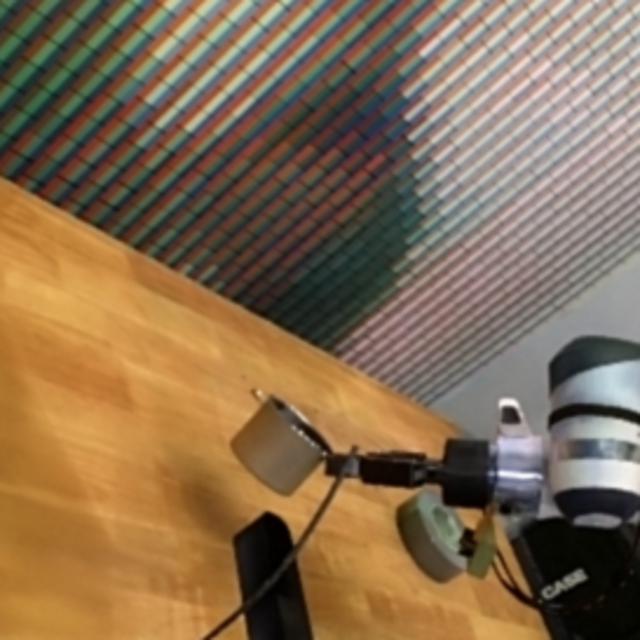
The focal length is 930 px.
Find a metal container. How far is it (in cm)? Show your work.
Position in the image: (277, 425)
Edges: (251, 420), (309, 478)
Size in pixels = sqrt((309 - 251)^2 + (478 - 420)^2) = 82 px
Actual size: about 8.8 cm
Distance from the camera = focal length * actual size / size in pixels = 930 * 8.8 / 82 = 99.8 cm
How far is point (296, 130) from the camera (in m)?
1.511
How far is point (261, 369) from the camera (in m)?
1.363
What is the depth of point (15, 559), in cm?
79.6
